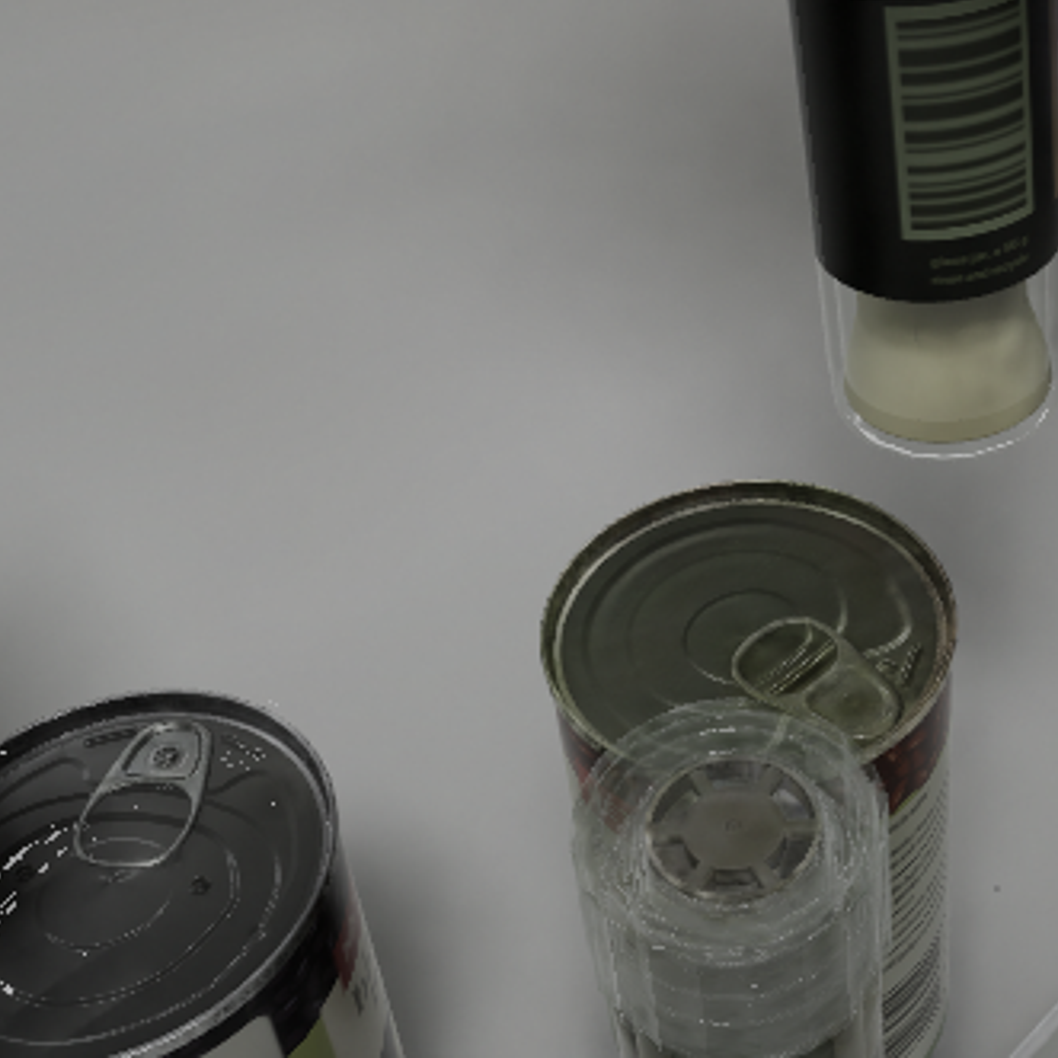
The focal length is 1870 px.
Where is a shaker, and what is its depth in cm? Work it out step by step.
Location: (739, 938)
Opposite edges: (576, 877), (890, 877)
Size in pixels = 890 - 576 = 314 px
Actual size ≈ 4.6 cm
Distance = focal length × actual size / size in pixels = 1870 × 4.6 / 314 = 27.4 cm
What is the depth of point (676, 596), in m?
0.348
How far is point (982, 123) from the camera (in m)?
0.289
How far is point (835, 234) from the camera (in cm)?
30.9
